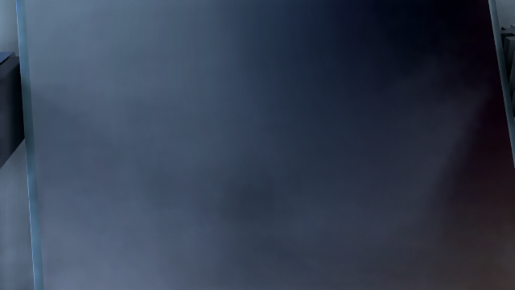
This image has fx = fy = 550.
Input: need to line up on the spot at (16, 32), how much each way
Measure in centimetres. Number only. Use signs: + is right and up.
Output: -5.1, +0.2
Input: In the end effector's frame, what is the left/right and up/down move toward the spot at (3, 40)? Measure in centimetres. Number only. Positive means right and up.
Output: -5.4, +0.1
Input: what's the forward distance to the spot at (16, 32) from the fingertips along the gripper's axis
Measure in centimetres. Number only.
Output: 2.0
